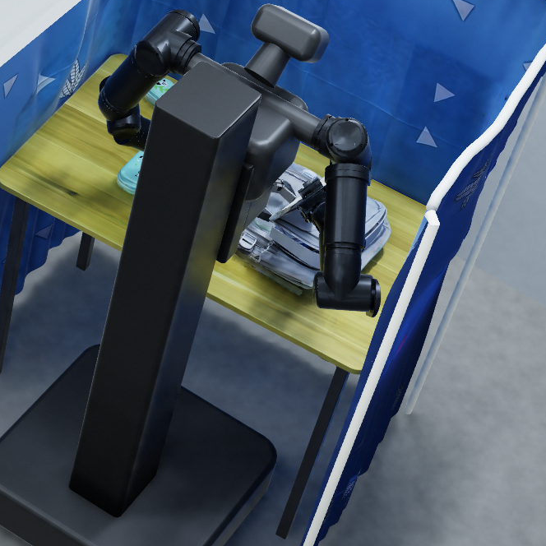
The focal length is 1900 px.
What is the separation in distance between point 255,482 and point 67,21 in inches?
47.81

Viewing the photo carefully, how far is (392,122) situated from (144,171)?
998 millimetres

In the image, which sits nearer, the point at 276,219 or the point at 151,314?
the point at 151,314

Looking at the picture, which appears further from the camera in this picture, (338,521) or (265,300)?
(338,521)

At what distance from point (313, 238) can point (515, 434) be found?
1184 mm

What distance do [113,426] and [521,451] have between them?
140.0 cm

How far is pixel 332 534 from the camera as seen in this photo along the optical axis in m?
4.907

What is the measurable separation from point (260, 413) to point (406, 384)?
403mm

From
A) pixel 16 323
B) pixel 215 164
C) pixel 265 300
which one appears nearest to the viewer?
pixel 215 164

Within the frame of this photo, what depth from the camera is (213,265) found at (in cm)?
408.7

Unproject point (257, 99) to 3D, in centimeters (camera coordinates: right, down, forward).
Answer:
(-3.0, -34.2, 374.1)

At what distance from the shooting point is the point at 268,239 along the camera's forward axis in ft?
14.654

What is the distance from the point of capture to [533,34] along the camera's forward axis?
4279 millimetres

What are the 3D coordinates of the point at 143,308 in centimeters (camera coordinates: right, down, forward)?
(-27.5, 7.6, 403.2)

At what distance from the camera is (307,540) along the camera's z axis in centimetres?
434.4

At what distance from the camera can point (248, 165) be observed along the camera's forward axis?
3.885 metres

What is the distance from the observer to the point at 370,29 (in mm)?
4494

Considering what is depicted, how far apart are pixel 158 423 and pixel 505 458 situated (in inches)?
48.43

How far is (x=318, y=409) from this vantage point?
5188mm

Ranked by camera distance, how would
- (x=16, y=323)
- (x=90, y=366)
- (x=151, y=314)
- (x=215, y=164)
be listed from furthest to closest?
(x=16, y=323)
(x=90, y=366)
(x=151, y=314)
(x=215, y=164)

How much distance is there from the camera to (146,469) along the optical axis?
14.840ft

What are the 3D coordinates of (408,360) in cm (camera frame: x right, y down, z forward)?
(34.2, 22.2, 481.2)

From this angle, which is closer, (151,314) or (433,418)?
(151,314)
